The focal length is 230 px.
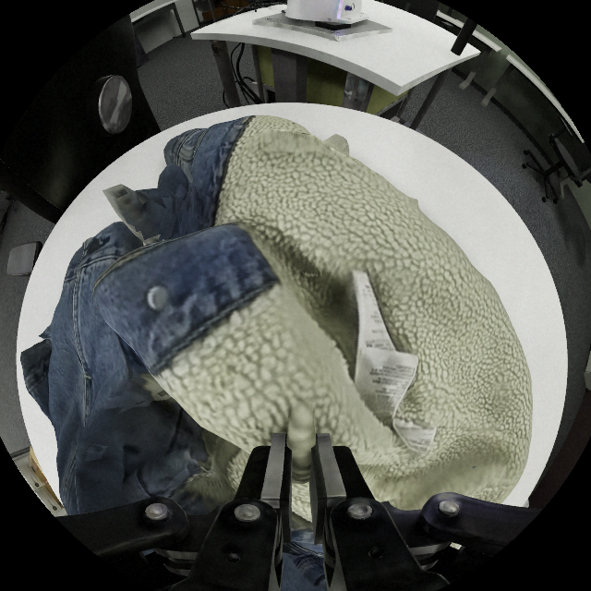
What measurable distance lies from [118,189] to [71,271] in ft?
0.613

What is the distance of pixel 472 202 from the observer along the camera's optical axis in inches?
8.70

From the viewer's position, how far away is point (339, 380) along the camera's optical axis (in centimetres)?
9.5

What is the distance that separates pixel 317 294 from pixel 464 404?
136 mm

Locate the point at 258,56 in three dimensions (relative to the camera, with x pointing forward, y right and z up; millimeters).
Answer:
(439, -125, 795)

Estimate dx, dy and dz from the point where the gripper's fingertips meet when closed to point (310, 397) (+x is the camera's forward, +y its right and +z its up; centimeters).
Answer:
(0.2, 0.4, 2.4)

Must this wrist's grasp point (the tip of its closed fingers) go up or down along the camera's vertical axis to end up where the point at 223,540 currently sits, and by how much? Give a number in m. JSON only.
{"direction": "up", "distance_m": 0.019}

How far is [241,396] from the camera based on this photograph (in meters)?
0.072

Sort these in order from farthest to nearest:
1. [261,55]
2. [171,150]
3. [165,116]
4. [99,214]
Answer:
1. [165,116]
2. [261,55]
3. [99,214]
4. [171,150]

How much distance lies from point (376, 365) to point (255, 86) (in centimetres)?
103.5

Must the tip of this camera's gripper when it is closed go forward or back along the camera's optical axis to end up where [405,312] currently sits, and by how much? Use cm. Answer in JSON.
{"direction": "forward", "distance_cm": 5.3}

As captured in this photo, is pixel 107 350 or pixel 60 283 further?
pixel 60 283

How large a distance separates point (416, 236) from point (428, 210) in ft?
0.477

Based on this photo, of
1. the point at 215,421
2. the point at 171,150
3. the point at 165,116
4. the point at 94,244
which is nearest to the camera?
the point at 215,421

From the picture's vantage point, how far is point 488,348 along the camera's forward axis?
0.382ft

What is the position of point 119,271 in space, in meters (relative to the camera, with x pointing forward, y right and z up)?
(0.067, -0.067, 0.009)

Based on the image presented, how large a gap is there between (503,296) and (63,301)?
1.662 feet

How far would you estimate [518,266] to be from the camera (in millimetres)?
212

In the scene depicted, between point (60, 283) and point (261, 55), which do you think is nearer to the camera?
point (60, 283)

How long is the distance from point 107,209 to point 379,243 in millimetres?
335

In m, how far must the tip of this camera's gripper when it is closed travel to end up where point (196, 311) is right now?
0.068

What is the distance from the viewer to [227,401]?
0.072 meters

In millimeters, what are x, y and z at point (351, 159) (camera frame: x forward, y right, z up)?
(127, 37, 90)

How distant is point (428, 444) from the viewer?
0.380ft

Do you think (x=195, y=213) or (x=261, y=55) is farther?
(x=261, y=55)

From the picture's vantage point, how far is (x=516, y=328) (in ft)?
0.662

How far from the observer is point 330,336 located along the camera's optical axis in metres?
0.114
